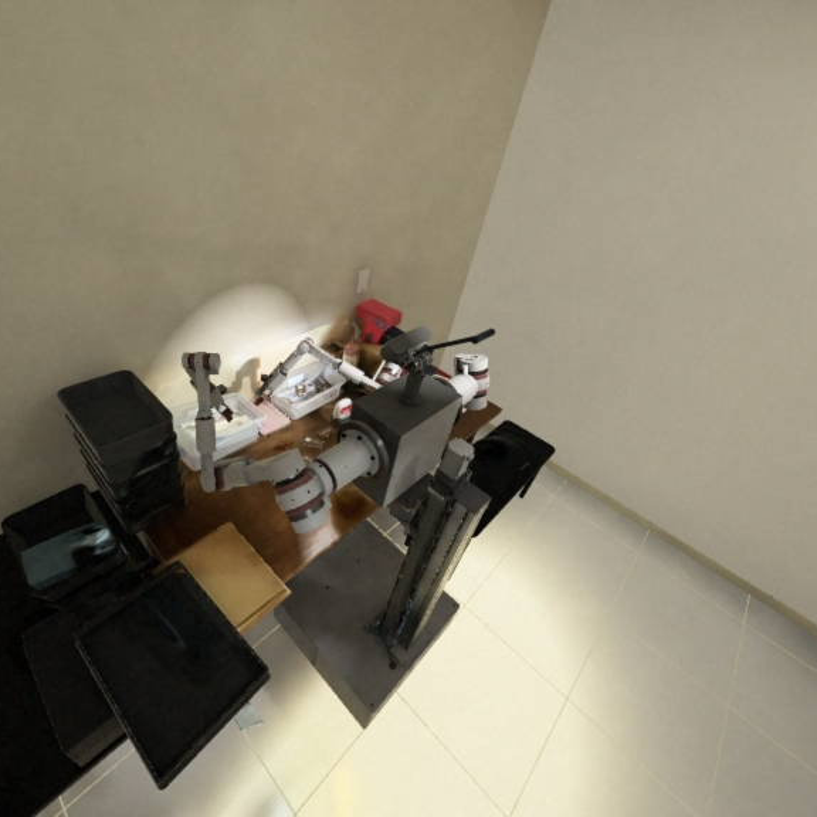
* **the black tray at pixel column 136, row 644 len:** 0.45 meters
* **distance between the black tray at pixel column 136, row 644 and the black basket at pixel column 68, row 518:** 0.58 meters
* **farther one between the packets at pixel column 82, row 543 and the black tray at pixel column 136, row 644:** the packets
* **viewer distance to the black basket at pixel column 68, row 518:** 1.43 meters
